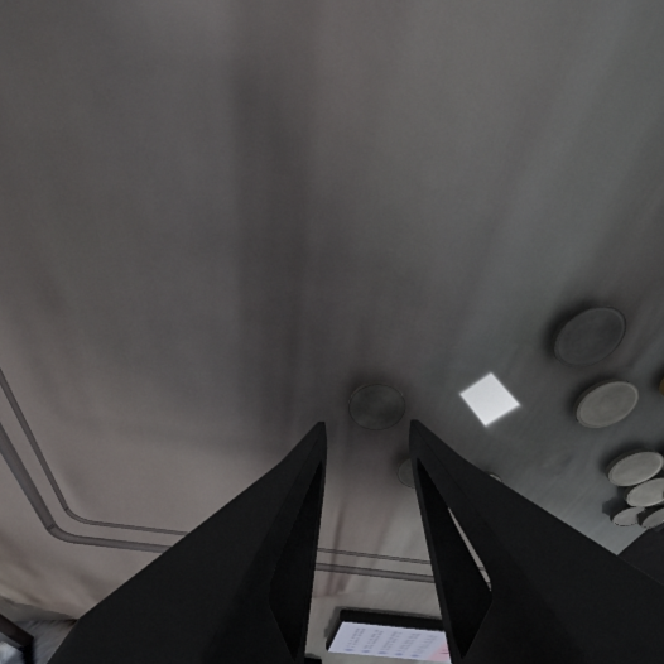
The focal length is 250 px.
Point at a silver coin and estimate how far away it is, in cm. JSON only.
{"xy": [367, 412], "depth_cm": 10.9}
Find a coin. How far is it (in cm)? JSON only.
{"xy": [626, 471], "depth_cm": 12.6}
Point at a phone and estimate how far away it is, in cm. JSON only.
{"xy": [405, 629], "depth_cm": 20.8}
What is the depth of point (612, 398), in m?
0.106
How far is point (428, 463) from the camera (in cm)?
7.7
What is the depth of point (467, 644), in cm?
6.3
